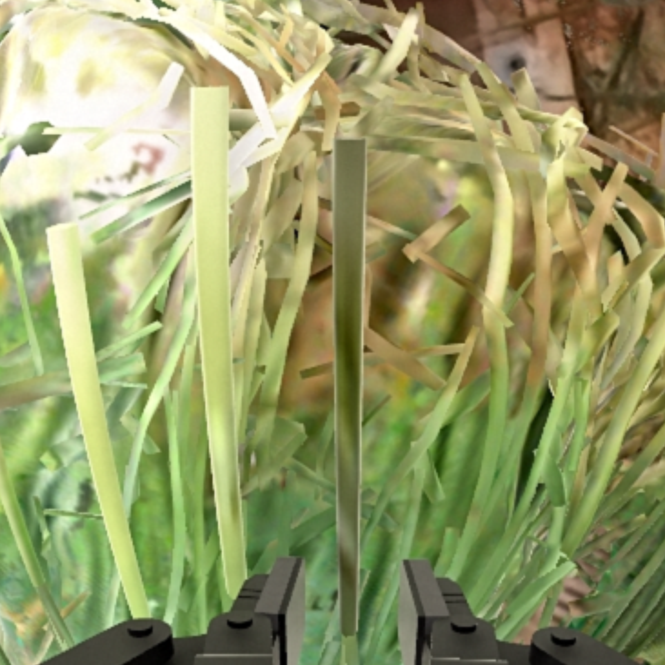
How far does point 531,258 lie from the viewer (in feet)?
0.450

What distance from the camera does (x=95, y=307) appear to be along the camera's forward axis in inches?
5.43

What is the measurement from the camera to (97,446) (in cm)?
13.2

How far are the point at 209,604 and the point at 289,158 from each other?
137 millimetres

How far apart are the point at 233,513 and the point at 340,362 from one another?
0.154 feet

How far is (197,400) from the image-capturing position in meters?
0.153

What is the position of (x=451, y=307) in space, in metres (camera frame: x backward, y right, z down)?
(-0.142, 0.027, -0.006)

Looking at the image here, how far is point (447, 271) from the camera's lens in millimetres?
135

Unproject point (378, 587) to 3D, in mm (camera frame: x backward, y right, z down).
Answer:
(-173, 14, 77)

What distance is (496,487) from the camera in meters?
0.156

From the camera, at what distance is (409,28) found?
17.7cm

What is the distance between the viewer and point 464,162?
13.4 cm

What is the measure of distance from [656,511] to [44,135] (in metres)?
0.264

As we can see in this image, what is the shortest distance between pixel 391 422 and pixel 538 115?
83 millimetres

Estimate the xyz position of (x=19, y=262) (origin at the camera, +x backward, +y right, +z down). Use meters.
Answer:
(-0.136, -0.075, -0.020)

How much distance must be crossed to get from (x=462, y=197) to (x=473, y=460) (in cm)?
6.9

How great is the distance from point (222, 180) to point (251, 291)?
3.4cm

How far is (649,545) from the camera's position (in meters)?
0.250
